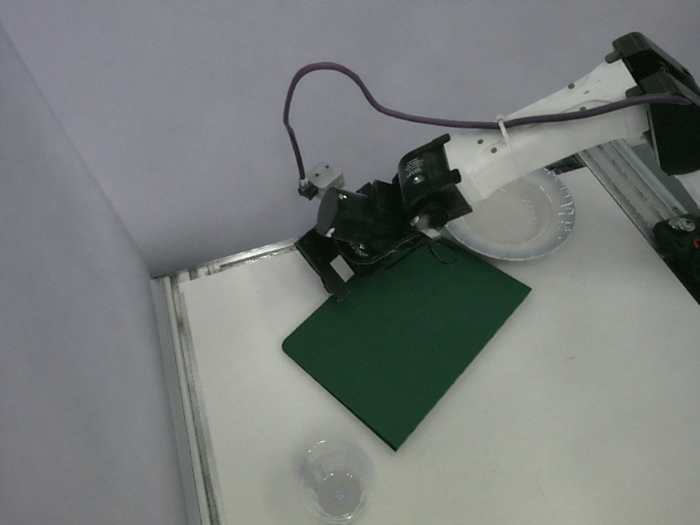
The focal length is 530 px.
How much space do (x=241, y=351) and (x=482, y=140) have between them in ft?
1.41

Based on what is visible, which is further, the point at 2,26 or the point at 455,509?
the point at 455,509

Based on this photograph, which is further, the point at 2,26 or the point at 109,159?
the point at 109,159

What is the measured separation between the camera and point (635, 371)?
712mm

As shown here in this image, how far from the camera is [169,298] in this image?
2.662ft

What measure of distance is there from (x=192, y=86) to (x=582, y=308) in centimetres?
60.3

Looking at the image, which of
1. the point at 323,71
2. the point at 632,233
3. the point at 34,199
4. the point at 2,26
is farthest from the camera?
the point at 632,233

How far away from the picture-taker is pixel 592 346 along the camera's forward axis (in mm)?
734

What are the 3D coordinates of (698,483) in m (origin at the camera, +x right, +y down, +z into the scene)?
(0.413, 0.262, 0.633)

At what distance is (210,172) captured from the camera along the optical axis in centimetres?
74.9

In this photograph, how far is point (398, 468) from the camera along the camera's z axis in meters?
0.65

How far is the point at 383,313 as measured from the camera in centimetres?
75.6

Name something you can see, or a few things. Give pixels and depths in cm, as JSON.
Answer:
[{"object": "clear cup", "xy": [338, 462], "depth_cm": 62.3}]

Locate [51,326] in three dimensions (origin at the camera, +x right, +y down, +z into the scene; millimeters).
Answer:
(-236, 51, 423)

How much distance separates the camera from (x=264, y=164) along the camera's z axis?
77.0cm

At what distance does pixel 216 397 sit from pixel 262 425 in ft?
0.24

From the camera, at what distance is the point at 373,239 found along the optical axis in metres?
0.63

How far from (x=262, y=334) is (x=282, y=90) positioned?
1.089ft
